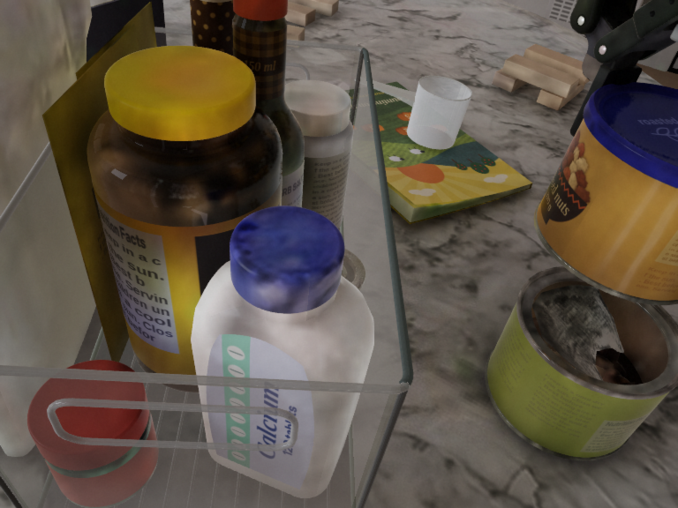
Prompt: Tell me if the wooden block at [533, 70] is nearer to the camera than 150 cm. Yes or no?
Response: Yes

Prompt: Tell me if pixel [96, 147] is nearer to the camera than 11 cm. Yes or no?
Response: No

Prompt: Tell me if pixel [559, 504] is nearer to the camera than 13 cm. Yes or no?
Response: No

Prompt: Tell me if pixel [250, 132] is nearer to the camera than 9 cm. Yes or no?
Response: No

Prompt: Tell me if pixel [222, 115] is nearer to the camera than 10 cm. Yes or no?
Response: No

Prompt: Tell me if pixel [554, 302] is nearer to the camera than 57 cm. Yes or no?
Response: Yes

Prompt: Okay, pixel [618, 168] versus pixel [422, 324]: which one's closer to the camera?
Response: Pixel [618, 168]

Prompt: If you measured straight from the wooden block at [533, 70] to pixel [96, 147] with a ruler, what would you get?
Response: 50.1 cm

